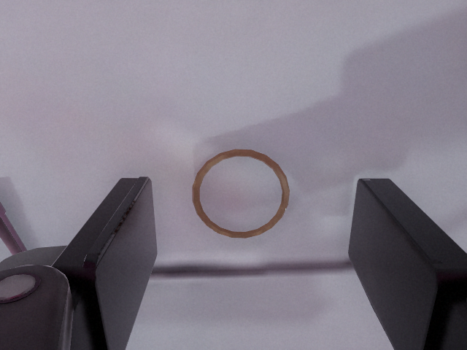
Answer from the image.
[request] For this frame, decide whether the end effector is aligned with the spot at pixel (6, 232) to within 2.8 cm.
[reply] Nope.
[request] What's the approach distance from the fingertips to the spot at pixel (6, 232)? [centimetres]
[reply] Approx. 0.5 cm.
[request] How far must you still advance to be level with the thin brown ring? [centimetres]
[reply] Approx. 0.7 cm.
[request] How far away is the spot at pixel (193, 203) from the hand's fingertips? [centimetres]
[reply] Approx. 1.7 cm.
